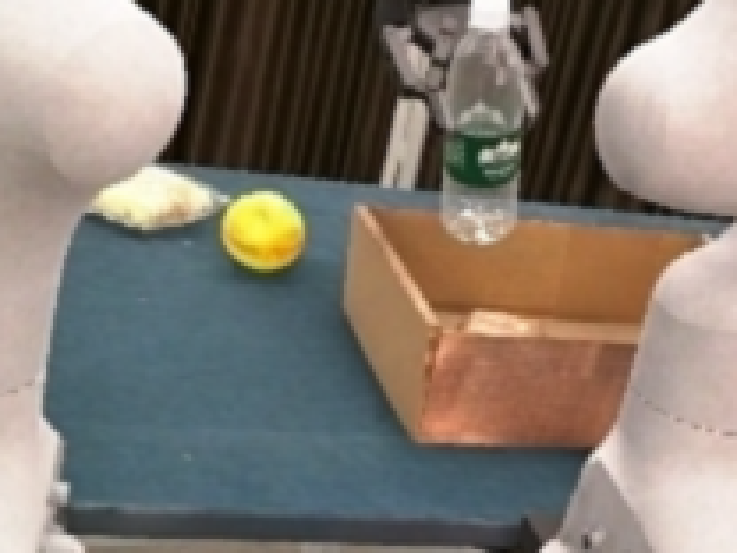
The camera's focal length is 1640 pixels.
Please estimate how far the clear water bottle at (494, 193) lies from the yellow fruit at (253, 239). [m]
0.28 m
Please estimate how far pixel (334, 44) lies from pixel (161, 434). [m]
1.00 m
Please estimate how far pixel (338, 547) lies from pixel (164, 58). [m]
1.73 m
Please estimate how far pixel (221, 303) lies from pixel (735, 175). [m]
0.62 m
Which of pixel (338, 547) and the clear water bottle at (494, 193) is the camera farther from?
Pixel (338, 547)
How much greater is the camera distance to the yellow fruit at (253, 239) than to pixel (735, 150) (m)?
0.56 m
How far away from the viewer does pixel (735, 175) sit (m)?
1.00 m
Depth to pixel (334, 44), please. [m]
2.17 m
